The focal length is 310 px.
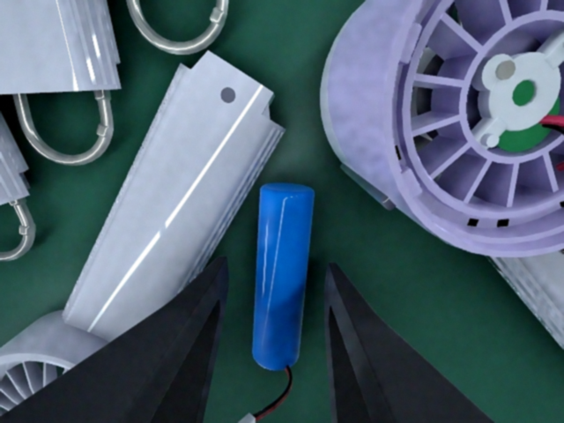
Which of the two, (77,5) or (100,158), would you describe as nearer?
(77,5)

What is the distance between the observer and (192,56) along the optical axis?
0.339ft

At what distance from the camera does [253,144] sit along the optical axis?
100 mm

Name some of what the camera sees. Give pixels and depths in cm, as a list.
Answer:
- blue battery [278,203]: 9.7 cm

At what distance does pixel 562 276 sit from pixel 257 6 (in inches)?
4.70

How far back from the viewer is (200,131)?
98 millimetres

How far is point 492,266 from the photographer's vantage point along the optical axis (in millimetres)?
121

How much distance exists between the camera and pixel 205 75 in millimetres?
94

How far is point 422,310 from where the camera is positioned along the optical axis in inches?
5.01

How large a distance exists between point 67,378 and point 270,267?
0.06 meters

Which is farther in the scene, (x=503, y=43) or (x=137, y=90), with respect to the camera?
(x=137, y=90)

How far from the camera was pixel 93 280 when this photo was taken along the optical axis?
0.11m

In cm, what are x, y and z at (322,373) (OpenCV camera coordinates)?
(1.8, 7.2, 13.6)

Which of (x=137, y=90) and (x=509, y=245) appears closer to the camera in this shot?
(x=509, y=245)

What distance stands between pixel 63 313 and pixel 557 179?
16.7cm

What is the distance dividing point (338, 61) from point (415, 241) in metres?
0.07

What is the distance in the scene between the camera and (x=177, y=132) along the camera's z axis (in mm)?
98

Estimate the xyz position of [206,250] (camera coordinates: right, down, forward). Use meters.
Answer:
(-0.028, 0.015, 0.115)
